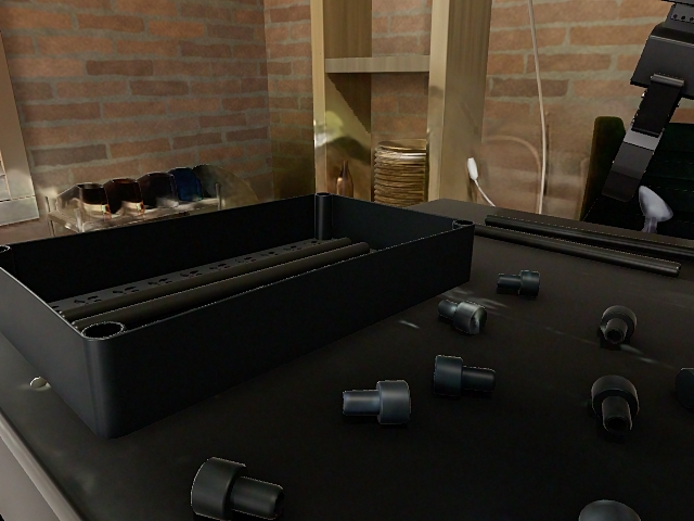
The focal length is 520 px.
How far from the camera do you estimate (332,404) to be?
268 mm

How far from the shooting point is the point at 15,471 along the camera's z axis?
28.1 centimetres

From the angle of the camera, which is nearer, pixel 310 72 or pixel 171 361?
pixel 171 361

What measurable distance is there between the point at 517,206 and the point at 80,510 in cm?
159.2

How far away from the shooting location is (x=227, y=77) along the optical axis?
2015 mm

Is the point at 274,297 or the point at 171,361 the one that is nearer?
the point at 171,361

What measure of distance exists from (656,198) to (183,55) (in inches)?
61.38

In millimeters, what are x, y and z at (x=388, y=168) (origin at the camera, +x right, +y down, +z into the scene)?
(130, -285, 1624)

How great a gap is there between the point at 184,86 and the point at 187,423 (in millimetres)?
1849

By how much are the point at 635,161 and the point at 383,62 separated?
116.6 cm

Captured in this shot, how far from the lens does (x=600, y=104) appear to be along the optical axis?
141.3cm

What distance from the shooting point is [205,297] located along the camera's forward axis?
0.38 m

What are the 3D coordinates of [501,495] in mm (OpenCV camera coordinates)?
(62, 94, 210)

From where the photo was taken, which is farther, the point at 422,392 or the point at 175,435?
the point at 422,392

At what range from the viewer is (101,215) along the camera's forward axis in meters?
1.39

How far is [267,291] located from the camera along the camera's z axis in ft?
0.95

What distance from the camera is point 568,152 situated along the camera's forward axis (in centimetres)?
149.6
